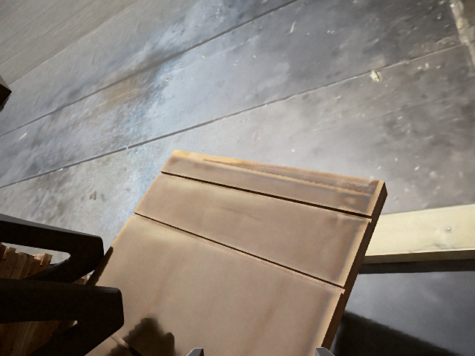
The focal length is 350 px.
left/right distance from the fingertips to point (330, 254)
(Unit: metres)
0.025 m right.
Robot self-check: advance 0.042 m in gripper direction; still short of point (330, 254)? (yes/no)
no
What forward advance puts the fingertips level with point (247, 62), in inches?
14.7 in more.
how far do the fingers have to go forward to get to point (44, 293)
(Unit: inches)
Around 0.3 in forward.
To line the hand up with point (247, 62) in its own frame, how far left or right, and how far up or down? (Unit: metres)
You'd move 0.003 m left and 0.119 m up.
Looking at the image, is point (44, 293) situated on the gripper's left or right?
Going by the photo, left.
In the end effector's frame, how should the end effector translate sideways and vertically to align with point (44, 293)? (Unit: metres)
It's 0.067 m left and 0.019 m up.
